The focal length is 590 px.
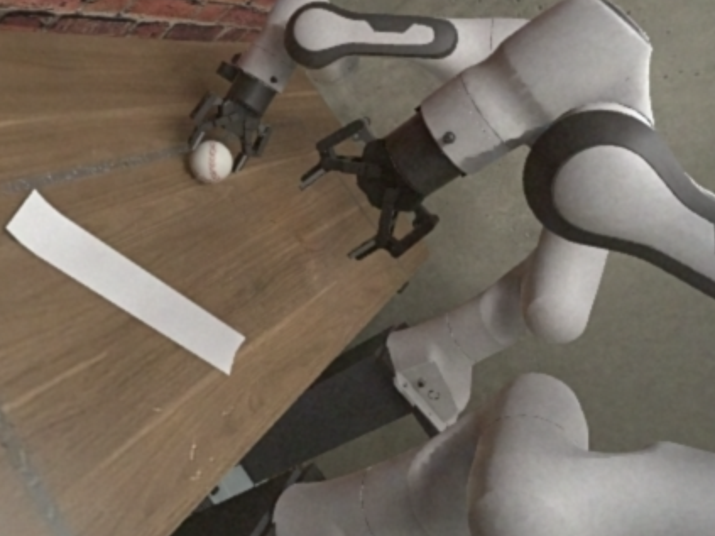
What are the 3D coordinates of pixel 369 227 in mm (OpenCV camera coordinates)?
(26, -103, 1471)

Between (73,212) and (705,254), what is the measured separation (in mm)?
724

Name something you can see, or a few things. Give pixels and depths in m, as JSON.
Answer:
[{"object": "white paper strip", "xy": [56, 242], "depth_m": 0.734}, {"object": "white baseball", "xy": [213, 159], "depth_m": 0.990}]

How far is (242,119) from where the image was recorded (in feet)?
3.304

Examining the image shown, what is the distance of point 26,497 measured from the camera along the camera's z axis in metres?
0.573

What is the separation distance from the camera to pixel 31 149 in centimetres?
77.5

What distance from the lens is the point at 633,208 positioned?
16.94 inches

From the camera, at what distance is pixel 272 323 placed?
99.9 centimetres

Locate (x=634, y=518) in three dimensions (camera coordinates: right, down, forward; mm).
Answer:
(247, 223, 577)

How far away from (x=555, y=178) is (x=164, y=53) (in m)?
0.967

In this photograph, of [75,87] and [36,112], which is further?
[75,87]

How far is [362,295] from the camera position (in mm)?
1279

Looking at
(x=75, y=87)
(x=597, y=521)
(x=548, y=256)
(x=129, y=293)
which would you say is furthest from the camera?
(x=548, y=256)

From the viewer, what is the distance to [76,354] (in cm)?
68.7

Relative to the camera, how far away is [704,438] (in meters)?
1.597

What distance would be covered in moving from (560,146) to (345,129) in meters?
0.231

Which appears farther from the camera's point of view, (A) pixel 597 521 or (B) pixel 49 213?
(B) pixel 49 213

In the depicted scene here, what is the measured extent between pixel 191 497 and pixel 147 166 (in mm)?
520
